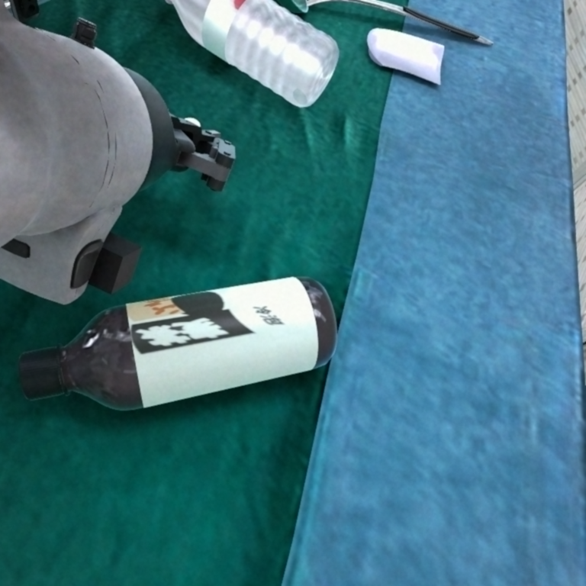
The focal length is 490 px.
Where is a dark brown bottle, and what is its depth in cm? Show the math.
Pixel: (173, 340)
Endpoints: (61, 370), (334, 315)
Size in the image = √((334 − 61)² + (370 − 315)²) = 278 px
Physical size ≈ 16.6 cm
Distance = focal length × physical size / size in the image = 490 × 16.6 / 278 = 29.3 cm
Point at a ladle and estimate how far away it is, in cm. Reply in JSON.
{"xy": [415, 14], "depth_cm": 56.9}
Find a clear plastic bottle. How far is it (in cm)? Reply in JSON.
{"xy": [239, 24], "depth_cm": 43.6}
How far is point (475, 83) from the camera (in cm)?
56.5
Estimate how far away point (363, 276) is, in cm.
41.0
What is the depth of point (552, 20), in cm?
66.7
